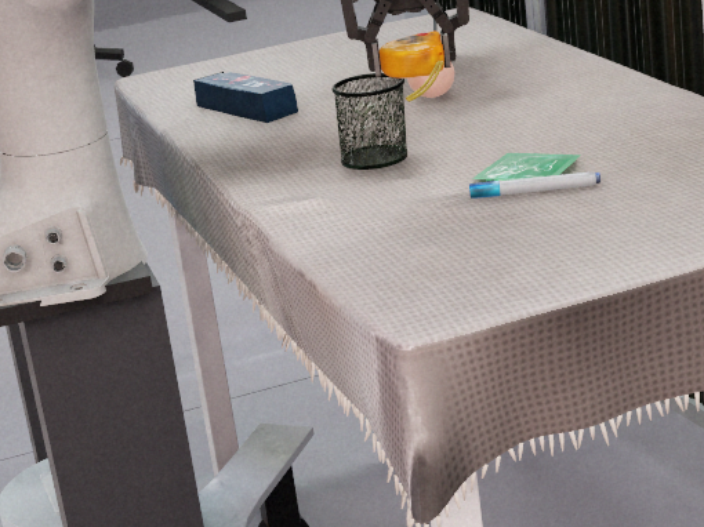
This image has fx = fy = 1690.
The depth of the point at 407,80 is 2.22 m.
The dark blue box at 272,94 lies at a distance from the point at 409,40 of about 0.42 m.
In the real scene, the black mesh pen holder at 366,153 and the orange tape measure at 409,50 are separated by 0.20 m, point to point.
